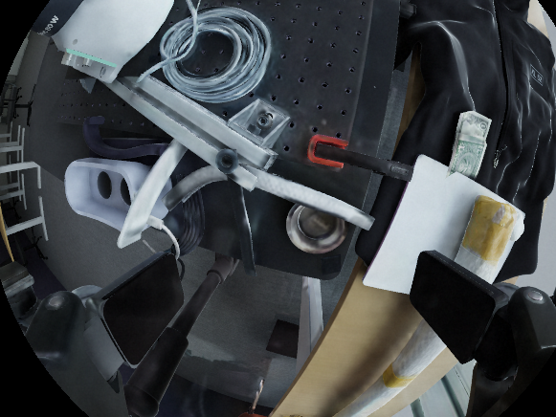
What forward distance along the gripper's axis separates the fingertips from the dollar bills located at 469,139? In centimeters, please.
Approx. 14.6 centimeters

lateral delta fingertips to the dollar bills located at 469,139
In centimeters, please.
Right 23.9 centimeters

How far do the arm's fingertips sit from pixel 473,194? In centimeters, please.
Approx. 30.7 centimeters

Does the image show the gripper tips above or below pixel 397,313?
Above

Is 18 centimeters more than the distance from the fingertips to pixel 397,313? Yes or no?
No

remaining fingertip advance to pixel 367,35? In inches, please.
Approx. 5.1 inches

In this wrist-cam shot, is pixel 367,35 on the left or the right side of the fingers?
Right

